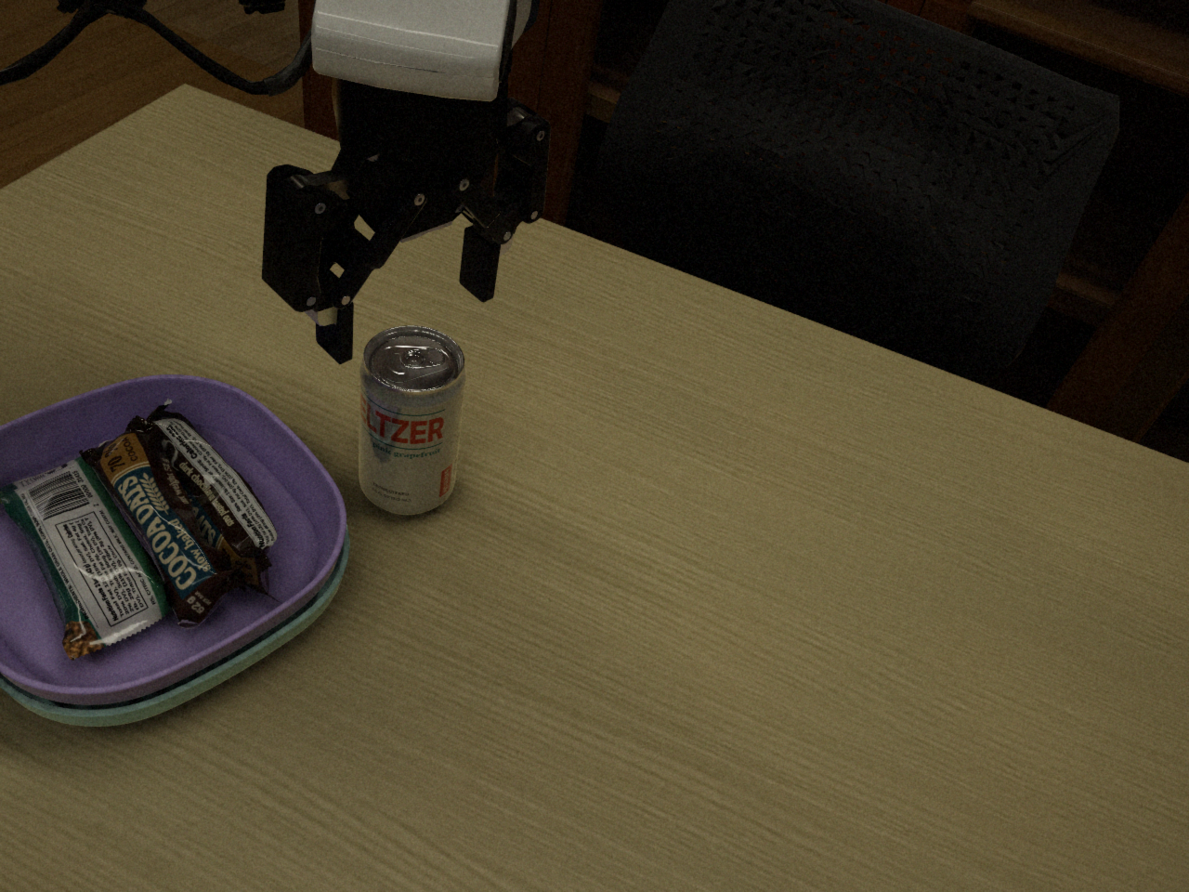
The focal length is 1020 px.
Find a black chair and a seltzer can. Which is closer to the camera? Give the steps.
Black chair: at (976, 346), depth ≈ 96.7 cm
Seltzer can: at (395, 401), depth ≈ 53.6 cm
Depths: 53.6 < 96.7
Answer: seltzer can
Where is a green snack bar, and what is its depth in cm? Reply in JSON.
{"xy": [83, 549], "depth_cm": 49.7}
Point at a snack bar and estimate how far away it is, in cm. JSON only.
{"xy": [181, 547], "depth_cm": 49.9}
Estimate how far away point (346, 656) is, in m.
0.537
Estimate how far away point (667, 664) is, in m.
0.567
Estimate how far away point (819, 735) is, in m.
0.553
